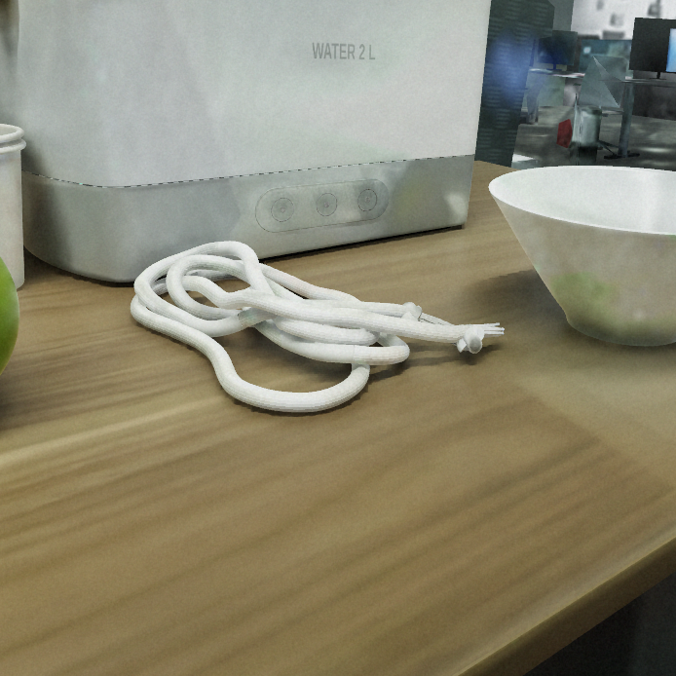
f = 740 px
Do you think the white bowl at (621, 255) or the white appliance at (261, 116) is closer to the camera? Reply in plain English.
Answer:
The white bowl is the nearer one.
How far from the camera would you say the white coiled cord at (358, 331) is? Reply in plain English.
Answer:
253 millimetres, roughly.
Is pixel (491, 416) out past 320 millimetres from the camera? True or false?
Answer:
false
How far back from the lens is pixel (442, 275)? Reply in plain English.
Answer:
Around 363 millimetres.
